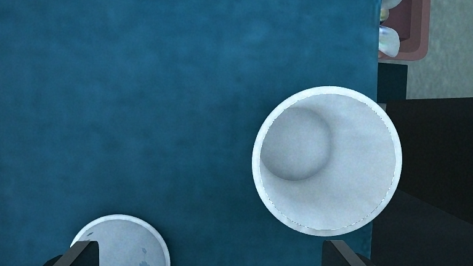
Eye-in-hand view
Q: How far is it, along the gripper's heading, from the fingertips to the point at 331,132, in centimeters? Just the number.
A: 10.5
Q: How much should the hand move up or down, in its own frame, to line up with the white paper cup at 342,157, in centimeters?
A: 2.5 up
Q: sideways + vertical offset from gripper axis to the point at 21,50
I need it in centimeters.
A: 13.2 to the left, 9.6 up
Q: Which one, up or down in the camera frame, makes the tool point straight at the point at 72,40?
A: up
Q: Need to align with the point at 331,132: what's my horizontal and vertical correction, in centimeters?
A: 8.3 to the right, 4.0 up
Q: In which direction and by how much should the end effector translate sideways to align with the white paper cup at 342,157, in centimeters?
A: 8.5 to the right
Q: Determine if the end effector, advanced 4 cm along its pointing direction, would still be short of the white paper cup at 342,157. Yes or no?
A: yes
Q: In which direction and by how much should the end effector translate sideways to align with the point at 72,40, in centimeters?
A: 9.7 to the left
